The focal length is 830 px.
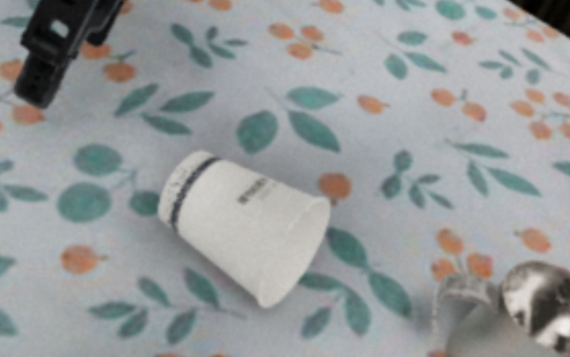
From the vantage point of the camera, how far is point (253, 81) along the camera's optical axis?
0.665 metres

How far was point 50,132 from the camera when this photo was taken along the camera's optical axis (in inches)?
22.51

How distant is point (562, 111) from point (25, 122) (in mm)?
463

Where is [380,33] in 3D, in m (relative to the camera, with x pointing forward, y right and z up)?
(0.756, 0.087, 0.132)

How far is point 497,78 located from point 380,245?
25.7 centimetres

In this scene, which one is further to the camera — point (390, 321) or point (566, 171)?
point (566, 171)

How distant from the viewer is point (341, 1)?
777 mm

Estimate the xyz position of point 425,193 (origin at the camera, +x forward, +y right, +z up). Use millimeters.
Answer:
(627, 106, -12)

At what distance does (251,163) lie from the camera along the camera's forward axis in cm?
60.1

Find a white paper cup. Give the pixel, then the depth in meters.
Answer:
[242,241], 0.483 meters

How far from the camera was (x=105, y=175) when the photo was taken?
1.832 feet

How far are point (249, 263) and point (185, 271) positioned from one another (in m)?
0.058

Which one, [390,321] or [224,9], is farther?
[224,9]

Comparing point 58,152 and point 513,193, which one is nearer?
point 58,152

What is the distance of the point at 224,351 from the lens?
49.0cm

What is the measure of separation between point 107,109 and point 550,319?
1.091 feet

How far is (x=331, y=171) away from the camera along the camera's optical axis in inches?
24.29

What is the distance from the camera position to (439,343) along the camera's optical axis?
0.535 metres

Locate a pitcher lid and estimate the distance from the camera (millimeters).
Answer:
[558, 304], 476 millimeters
